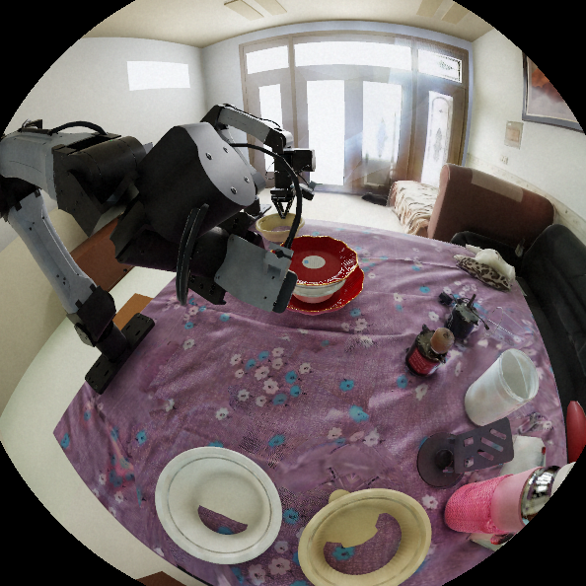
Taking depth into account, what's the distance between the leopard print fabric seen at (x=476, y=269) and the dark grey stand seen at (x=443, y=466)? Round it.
~0.53 meters
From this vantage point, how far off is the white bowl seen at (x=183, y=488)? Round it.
~0.19 meters
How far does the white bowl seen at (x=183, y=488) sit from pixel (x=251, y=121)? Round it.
~0.83 meters
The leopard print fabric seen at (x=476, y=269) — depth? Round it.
~0.50 meters
